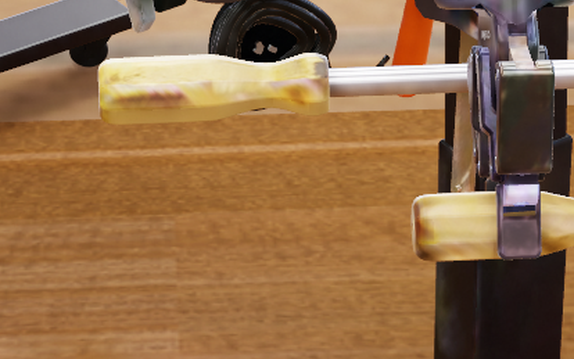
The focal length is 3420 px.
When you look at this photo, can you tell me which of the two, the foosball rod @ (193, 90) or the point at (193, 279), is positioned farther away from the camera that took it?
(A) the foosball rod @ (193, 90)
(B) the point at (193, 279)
B
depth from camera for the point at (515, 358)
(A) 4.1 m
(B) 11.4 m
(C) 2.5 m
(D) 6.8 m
C
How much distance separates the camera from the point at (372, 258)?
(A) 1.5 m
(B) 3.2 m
B
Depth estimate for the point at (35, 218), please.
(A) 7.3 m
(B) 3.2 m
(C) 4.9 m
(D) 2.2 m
B
